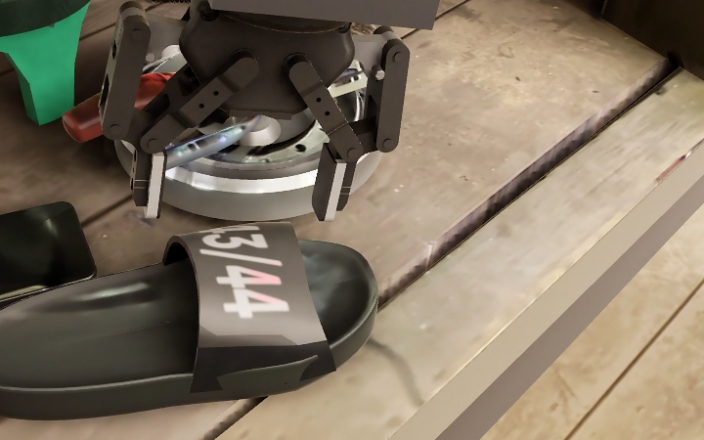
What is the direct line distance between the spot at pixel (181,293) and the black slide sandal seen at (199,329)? Approx. 65 mm
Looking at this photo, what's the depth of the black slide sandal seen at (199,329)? Approx. 486 mm
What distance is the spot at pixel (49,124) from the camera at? Approx. 679 mm
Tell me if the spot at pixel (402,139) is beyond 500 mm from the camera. Yes
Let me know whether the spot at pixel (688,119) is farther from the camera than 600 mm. Yes
